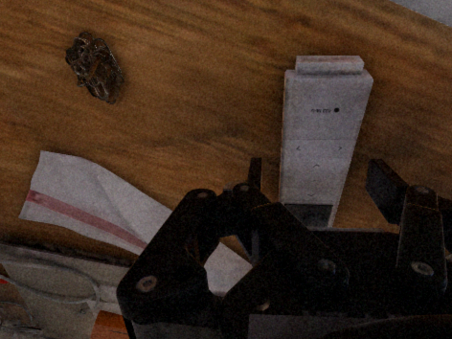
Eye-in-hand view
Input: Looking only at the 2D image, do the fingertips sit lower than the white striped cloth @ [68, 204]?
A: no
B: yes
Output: A
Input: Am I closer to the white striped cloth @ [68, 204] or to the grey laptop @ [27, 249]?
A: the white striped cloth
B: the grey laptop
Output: A
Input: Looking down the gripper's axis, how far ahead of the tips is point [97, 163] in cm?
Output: 1.3 cm
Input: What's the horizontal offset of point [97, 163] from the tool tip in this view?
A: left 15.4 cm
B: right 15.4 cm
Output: A
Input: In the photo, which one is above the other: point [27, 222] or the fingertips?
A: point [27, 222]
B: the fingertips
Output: B
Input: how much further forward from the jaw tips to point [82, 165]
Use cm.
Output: 1.0 cm
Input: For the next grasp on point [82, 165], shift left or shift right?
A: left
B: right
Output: A
